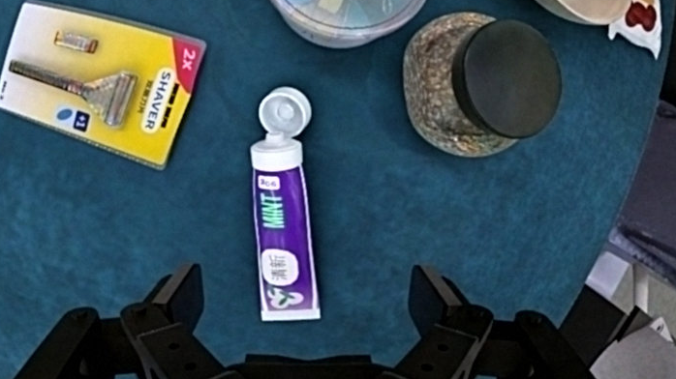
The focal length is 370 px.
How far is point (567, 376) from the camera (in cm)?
6.8
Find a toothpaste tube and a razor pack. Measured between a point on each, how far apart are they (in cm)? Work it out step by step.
Toothpaste tube: at (291, 212), depth ≈ 24.2 cm
Razor pack: at (75, 62), depth ≈ 23.9 cm
Offset in the image plane ≈ 20.7 cm
Depth offset = 24.2 - 23.9 = 0.3 cm
Total distance = √(offset in the image plane² + depth offset²) = √(20.7² + 0.3²) = 20.7 cm
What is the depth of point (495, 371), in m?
0.097
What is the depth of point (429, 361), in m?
0.074
